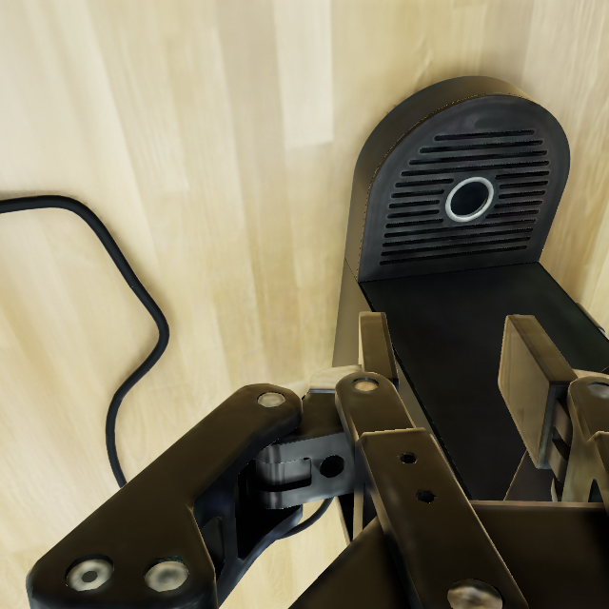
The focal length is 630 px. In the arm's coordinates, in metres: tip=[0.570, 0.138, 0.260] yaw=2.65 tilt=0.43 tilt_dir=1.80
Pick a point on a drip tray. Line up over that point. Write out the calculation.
Drip tray: pixel (507, 171)
Spot straight below the gripper: (282, 79)
Error right in the image ≈ 0.118 m
Error up in the image ≈ -0.054 m
Image right, in the arm's axes = (cos(yaw), sin(yaw)) = (cos(2.65), sin(2.65)) = (-0.882, 0.472)
Image up, in the arm's axes = (-sin(yaw), cos(yaw)) = (-0.472, -0.882)
Move = error right × image right + error up × image up = 0.118 × (-0.882, 0.472) + (-0.054) × (-0.472, -0.882) = (-0.079, 0.103) m
Goal = tip + move = (0.570, 0.138) + (-0.079, 0.103) = (0.491, 0.241) m
Distance to move = √((-0.079)² + 0.103²) = 0.130 m
Already lined up (within 0.02 m)? 0.130 ≥ 0.02, so no
